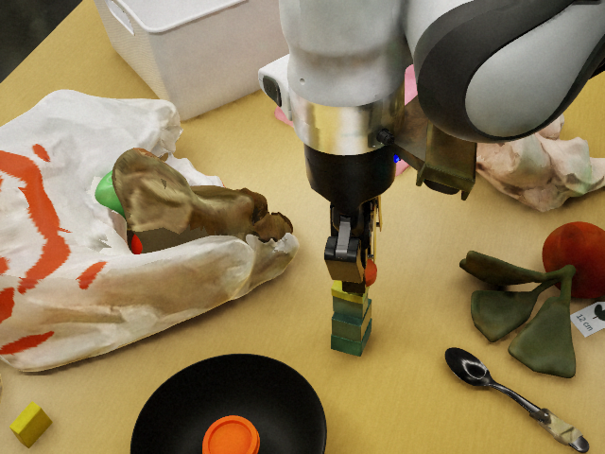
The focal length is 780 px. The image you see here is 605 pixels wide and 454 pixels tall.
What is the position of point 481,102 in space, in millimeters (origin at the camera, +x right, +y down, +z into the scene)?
(104, -72, 456)

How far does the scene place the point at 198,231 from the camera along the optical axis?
0.824m

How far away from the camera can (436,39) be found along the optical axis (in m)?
0.459

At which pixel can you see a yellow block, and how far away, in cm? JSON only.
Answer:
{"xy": [27, 430], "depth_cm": 74.8}

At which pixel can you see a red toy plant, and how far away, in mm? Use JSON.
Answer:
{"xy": [547, 341], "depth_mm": 785}

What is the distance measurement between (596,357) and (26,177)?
62.5 cm

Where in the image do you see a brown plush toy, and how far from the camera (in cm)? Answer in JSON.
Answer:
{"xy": [166, 225], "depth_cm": 82.6}

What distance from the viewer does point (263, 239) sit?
0.841 meters

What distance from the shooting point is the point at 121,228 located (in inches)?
34.74

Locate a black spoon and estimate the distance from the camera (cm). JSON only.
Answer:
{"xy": [555, 427], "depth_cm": 72.6}

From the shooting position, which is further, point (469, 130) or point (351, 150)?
point (351, 150)

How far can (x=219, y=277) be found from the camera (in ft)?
2.634

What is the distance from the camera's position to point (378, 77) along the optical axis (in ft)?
1.801

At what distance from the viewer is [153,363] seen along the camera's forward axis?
81.9 centimetres

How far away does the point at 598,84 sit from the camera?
1114 mm

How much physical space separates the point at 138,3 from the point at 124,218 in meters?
0.501

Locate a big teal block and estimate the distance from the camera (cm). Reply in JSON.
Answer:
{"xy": [354, 328], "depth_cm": 77.4}

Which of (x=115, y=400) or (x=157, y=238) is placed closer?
(x=115, y=400)

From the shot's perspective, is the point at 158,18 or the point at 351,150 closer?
the point at 351,150

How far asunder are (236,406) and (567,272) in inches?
14.21

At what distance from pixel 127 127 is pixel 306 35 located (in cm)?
48.0

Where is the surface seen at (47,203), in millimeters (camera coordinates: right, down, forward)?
(-275, -25, 847)
